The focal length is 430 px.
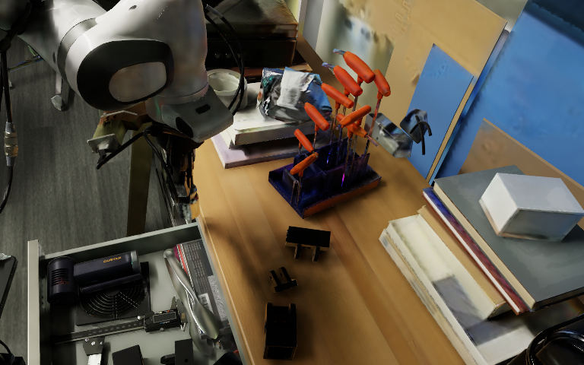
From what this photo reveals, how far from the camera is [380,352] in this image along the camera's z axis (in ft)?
2.21

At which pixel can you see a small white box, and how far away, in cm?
(503, 200), 63.5 cm

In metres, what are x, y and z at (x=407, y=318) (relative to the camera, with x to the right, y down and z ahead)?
(0.193, 0.226, 0.723)

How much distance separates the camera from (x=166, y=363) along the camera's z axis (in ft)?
2.49

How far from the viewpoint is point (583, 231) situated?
678mm

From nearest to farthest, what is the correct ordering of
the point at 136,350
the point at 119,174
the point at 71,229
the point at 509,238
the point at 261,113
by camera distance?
the point at 509,238 < the point at 136,350 < the point at 261,113 < the point at 71,229 < the point at 119,174

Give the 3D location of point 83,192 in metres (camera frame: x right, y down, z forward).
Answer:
(-0.987, 0.045, 2.048)

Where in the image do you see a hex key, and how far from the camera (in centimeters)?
(385, 91), 78.2 centimeters

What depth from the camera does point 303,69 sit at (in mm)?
1120

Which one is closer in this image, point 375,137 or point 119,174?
point 375,137

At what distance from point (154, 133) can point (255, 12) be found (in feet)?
2.18

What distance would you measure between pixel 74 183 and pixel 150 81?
1816mm

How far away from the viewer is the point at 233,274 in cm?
74.1

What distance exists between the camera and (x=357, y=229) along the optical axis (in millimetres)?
849

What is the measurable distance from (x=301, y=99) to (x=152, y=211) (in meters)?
1.32

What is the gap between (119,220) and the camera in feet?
6.41

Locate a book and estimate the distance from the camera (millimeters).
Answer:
(518,306), 594 millimeters

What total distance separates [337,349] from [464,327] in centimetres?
19.6

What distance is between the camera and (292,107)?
919mm

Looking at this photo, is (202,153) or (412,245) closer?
(412,245)
